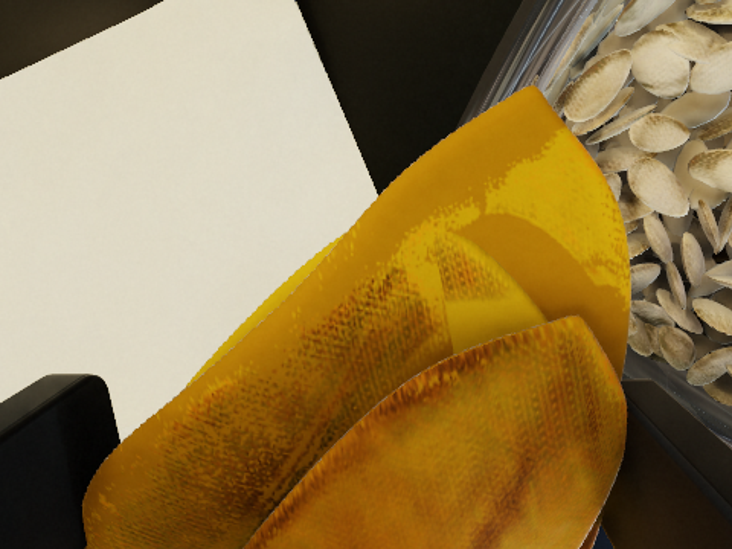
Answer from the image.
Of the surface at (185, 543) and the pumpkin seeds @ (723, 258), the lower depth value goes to the surface at (185, 543).
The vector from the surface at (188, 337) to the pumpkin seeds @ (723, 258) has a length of 178 millimetres.
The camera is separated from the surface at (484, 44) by 153 millimetres.
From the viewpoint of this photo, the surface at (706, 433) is 51 millimetres away.
